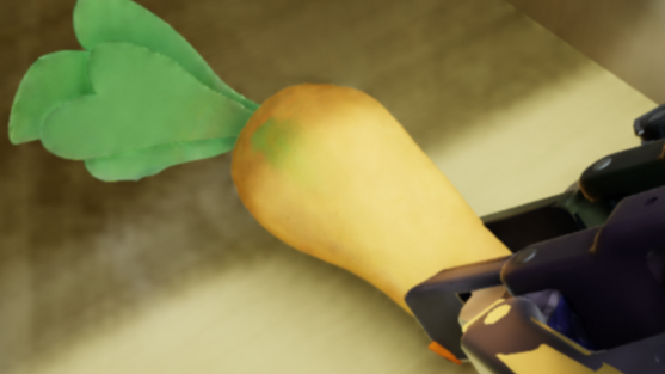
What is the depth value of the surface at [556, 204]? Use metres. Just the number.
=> 0.176
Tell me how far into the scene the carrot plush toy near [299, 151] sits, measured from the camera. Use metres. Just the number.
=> 0.193
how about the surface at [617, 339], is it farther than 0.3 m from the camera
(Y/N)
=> N
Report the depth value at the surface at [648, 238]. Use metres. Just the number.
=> 0.127
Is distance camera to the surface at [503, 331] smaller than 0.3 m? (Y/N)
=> Y
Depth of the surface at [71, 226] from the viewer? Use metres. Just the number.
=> 0.268
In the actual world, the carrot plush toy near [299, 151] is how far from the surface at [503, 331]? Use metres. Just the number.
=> 0.078
